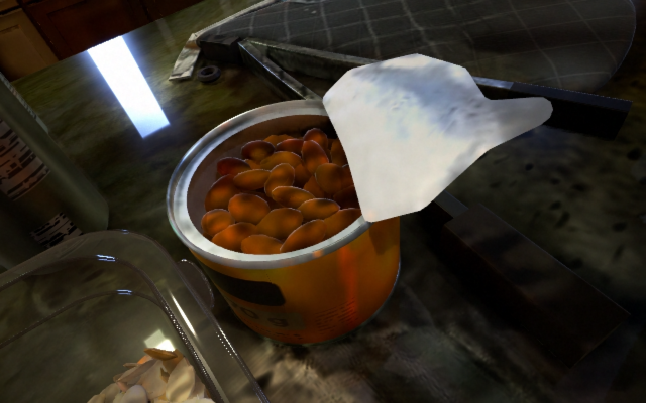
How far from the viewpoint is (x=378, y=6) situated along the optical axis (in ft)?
1.066

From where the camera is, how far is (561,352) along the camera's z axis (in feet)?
0.407

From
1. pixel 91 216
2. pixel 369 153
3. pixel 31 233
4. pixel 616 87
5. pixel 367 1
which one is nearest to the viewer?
pixel 369 153

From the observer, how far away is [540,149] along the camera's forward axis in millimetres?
200

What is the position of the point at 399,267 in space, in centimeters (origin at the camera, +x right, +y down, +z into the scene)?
(3.3, 2.9, 16.0)

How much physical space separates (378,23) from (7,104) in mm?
253

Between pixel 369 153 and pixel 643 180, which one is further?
pixel 643 180

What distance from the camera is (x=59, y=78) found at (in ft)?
1.214

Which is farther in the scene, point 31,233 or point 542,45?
point 542,45

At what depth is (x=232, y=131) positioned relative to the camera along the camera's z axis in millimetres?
155

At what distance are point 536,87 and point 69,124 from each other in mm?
342

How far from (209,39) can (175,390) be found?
30.2cm

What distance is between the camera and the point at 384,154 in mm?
113

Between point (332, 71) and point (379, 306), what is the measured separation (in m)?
0.191

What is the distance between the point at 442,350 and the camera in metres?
0.137

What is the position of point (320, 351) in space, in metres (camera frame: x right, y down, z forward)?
(-0.001, 0.059, 0.144)

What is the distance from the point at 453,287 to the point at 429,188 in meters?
0.074

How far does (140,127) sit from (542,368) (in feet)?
0.945

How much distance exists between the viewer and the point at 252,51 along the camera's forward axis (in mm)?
297

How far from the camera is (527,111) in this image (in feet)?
0.296

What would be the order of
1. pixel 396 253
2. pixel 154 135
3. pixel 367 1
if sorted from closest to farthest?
pixel 396 253 < pixel 154 135 < pixel 367 1

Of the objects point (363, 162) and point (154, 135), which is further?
point (154, 135)

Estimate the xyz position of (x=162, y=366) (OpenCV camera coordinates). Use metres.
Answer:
(-0.053, 0.055, 0.121)
